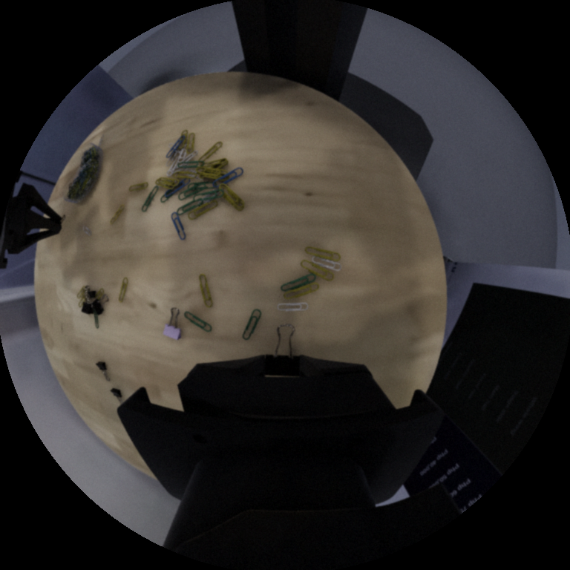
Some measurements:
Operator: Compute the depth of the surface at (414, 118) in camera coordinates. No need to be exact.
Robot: ~0.33m.
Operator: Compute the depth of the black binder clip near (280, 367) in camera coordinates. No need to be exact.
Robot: ~0.14m.
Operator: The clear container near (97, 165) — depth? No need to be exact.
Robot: ~0.16m.
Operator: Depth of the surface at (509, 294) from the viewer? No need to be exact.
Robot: ~0.25m.
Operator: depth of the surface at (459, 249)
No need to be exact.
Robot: ~0.59m.
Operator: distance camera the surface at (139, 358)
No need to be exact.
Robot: ~0.19m.
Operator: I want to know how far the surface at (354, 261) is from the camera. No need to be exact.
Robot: ~0.18m.
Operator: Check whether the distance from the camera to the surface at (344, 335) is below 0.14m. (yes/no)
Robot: No.
